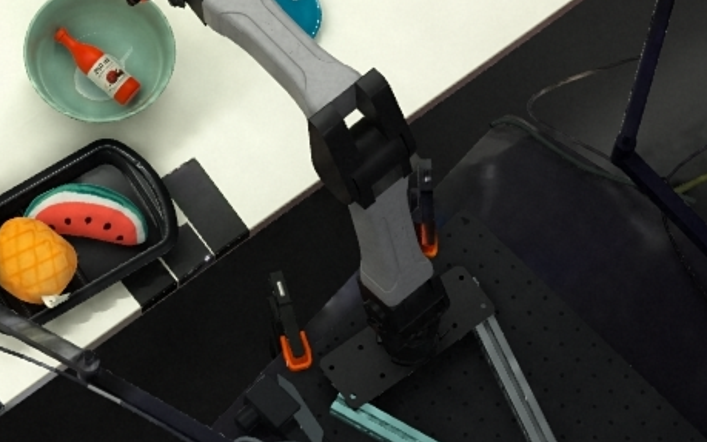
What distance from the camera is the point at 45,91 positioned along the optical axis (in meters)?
4.267

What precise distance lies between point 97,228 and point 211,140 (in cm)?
17.5

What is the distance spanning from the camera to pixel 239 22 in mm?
3938

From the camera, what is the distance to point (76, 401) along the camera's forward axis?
16.480 ft

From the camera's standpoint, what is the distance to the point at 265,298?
200.20 inches

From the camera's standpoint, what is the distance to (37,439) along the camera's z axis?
16.413 ft

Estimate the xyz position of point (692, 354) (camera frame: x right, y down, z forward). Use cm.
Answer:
(37.9, 15.0, 432.2)

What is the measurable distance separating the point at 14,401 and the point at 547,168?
66.4cm

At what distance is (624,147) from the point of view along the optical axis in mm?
4010

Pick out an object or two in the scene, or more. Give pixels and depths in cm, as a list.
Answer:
- watermelon plushie (94,205): 424.5 cm
- orange pineapple plushie (26,270): 418.4 cm

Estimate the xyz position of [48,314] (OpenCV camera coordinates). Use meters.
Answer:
(-0.333, 0.102, 4.220)

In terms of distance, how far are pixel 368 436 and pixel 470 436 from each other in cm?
11.2

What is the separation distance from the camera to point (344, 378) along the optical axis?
425.0 centimetres

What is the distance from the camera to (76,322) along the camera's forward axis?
4251 millimetres
